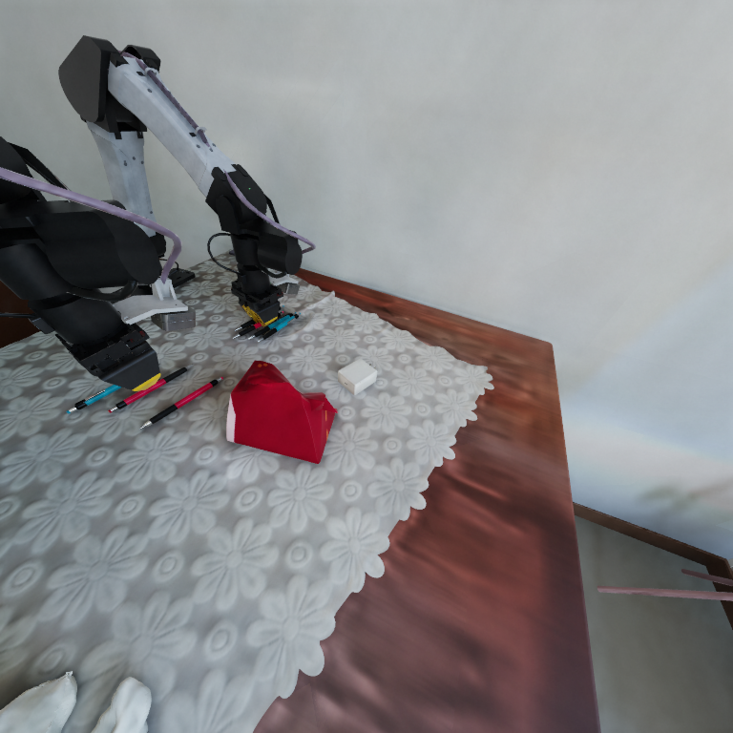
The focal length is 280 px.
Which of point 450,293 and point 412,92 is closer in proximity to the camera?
point 412,92

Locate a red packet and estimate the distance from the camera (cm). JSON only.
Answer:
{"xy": [301, 435], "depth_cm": 40.7}

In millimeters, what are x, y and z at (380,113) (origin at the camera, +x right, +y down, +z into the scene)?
(29, -532, 584)

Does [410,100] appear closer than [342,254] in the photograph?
Yes

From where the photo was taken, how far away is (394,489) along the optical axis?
1.308ft

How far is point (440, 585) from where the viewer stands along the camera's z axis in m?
0.324

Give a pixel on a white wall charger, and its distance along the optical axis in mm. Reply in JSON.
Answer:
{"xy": [360, 381], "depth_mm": 508}

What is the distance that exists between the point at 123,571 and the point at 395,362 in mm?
499

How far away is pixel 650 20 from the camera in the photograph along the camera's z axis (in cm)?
40.3

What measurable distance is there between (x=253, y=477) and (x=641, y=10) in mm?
870

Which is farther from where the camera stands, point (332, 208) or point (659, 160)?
point (332, 208)

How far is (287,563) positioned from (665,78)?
0.876 meters

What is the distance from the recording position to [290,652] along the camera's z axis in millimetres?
272

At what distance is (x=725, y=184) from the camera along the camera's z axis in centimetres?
47.1

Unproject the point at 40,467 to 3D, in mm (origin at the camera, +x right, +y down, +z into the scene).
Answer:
(-440, 136, 375)

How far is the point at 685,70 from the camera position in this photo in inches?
16.42

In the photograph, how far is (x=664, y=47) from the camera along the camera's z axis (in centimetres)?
41.2

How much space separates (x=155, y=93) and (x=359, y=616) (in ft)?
2.422

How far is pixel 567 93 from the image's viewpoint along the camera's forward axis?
18.58 inches
